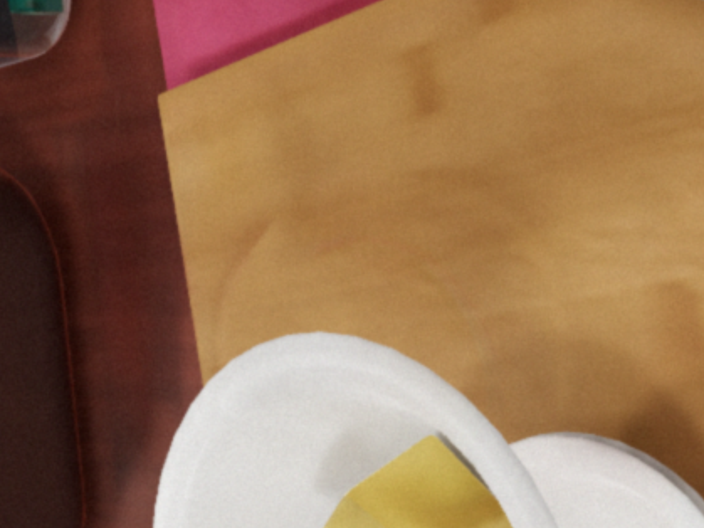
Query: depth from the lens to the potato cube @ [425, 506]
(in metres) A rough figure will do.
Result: 0.18m
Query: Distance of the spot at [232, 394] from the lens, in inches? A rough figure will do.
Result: 7in
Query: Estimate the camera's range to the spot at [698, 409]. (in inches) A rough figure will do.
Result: 11in
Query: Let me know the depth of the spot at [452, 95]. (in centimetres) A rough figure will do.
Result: 32cm
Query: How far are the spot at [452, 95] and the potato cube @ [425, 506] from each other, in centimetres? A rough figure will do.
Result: 18cm
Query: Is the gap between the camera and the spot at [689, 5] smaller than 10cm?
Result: no
